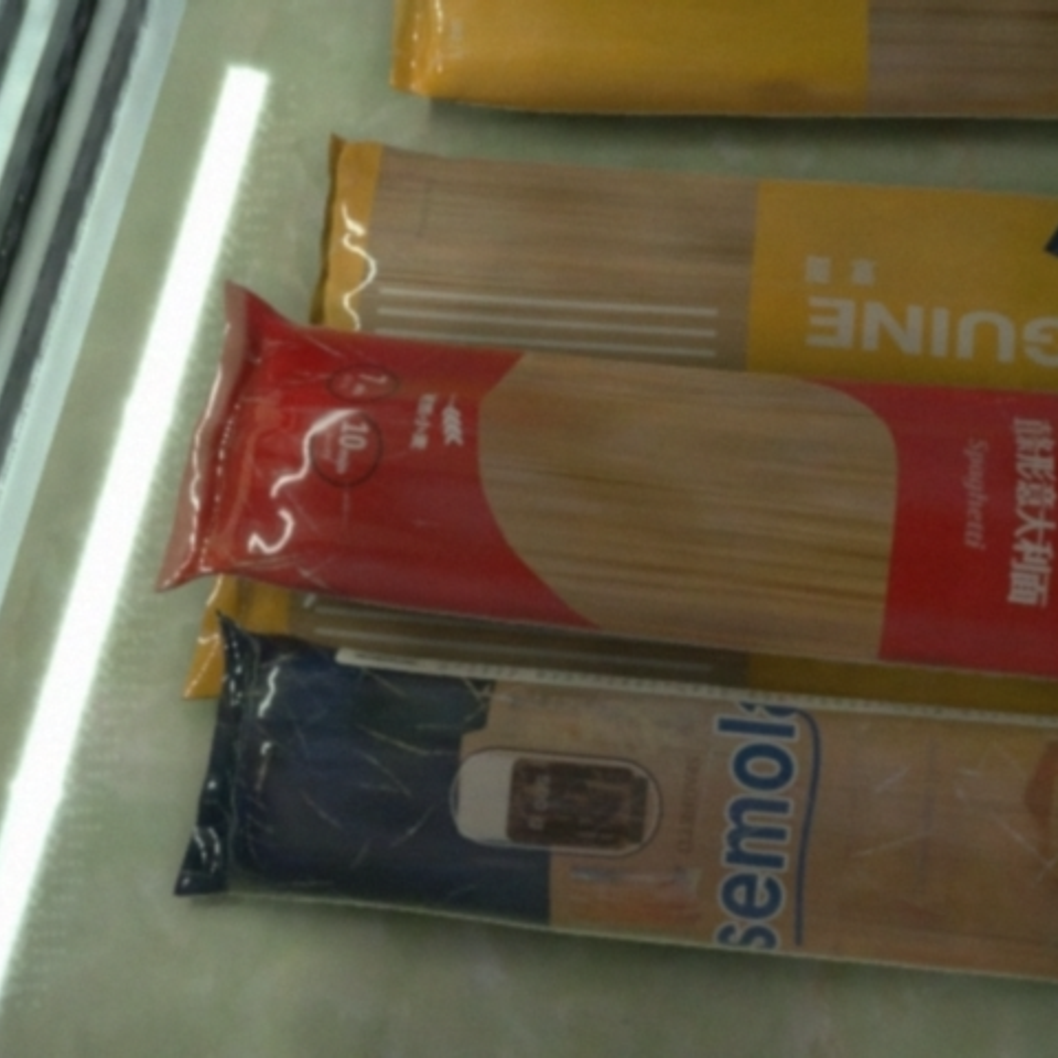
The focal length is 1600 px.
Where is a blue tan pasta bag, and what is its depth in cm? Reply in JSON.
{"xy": [995, 799], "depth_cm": 41.1}
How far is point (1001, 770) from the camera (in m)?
0.412
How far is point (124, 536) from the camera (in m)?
0.471
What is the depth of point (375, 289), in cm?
46.4
